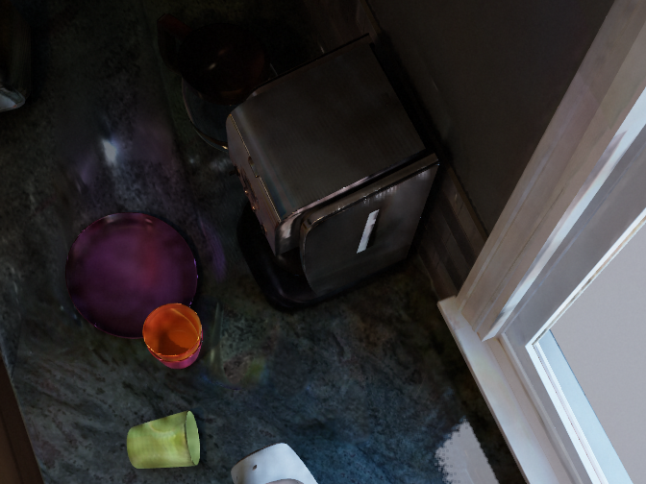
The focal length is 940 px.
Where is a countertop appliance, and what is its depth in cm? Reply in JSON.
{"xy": [341, 152], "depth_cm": 110.8}
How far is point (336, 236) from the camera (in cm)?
117.6
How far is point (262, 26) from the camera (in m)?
1.57
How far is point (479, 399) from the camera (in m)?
1.39
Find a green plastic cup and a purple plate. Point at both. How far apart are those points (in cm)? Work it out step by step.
Green plastic cup: at (172, 439), depth ≈ 126.2 cm
Purple plate: at (120, 277), depth ≈ 140.5 cm
Gap in the image plane ≈ 24.5 cm
Depth gap = 140.5 − 126.2 = 14.3 cm
Total distance = √(gap in the image plane² + depth gap²) = √(24.5² + 14.3²) = 28.4 cm
